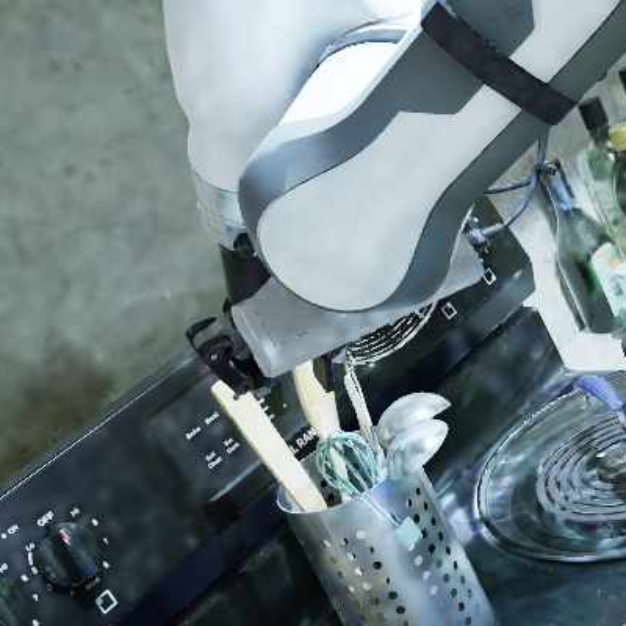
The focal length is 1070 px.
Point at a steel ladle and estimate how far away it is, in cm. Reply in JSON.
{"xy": [424, 446], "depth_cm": 79.0}
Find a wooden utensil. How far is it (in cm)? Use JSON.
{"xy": [285, 465], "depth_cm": 87.1}
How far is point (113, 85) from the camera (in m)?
1.06
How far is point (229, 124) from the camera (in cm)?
53.3
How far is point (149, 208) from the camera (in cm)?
107.4
